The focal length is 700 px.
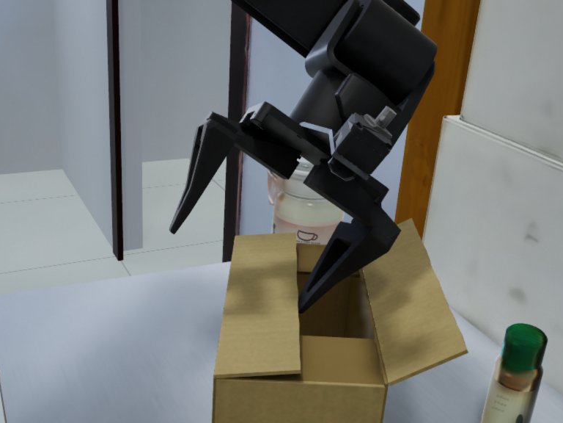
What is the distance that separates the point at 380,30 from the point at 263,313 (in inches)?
7.97

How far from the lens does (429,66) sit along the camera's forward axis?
46.5cm

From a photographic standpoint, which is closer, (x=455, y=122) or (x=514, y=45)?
(x=514, y=45)

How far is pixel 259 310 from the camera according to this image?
18.73 inches

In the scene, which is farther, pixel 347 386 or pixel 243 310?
pixel 243 310

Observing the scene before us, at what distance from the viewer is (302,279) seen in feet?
1.983

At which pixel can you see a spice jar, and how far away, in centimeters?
(518, 399), 52.6 centimeters

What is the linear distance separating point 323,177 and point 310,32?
0.431 ft

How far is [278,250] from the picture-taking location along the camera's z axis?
0.559 metres

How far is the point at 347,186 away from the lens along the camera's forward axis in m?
0.453

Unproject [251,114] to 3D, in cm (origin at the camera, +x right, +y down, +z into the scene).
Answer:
(-2.1, -6.6, 47.7)

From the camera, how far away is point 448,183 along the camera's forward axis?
741 mm

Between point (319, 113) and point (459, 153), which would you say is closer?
point (319, 113)

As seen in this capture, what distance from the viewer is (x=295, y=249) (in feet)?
1.836

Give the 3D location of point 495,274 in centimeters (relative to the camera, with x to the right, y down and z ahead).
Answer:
(21.4, 6.3, 68.9)

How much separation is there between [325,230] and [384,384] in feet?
0.942

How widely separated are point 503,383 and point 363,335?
0.118 m

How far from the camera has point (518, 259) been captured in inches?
25.91
